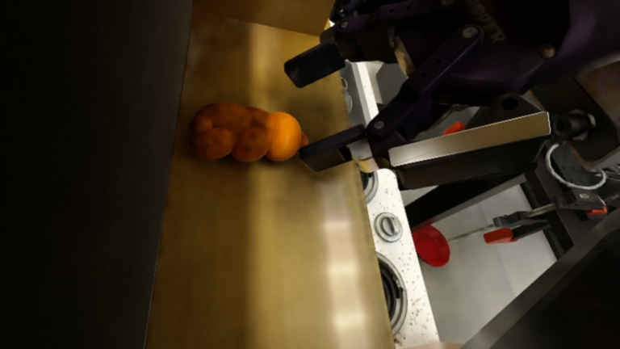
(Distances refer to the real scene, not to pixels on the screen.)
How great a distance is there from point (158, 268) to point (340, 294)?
103 mm

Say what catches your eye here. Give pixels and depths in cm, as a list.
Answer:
- lumpy orange toy (231, 131): 17.4 cm

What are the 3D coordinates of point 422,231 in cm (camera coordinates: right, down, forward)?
(47.5, 24.0, 116.7)

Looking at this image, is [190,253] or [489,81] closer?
[489,81]

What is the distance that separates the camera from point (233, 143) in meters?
0.174

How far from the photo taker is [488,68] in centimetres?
12.2

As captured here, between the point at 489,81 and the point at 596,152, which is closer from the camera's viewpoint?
the point at 489,81

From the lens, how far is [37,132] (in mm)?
48

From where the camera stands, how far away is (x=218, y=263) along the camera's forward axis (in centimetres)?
15.5

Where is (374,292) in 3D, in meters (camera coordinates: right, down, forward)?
(0.040, 0.074, 0.174)

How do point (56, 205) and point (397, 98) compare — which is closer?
point (56, 205)

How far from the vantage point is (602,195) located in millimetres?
457

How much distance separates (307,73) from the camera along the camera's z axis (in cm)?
18.6

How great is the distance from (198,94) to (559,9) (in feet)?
0.664

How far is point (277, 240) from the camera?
17.1cm

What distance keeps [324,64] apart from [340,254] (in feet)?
0.409

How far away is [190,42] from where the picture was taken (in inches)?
8.82

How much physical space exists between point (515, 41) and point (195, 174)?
0.592 feet
